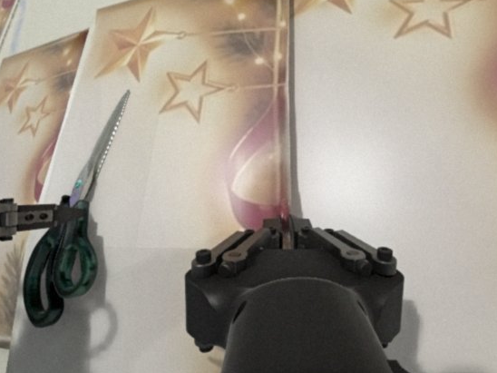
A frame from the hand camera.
The remaining forward travel before the fingers are even with the green handled scissors at (57,251) is 2.9 cm.
With respect to the gripper tips, the lateral displacement of the green handled scissors at (57,251) is 21.3 cm to the left.
Aiming the end effector at the green handled scissors at (57,251) requires, in the camera image, a move down.
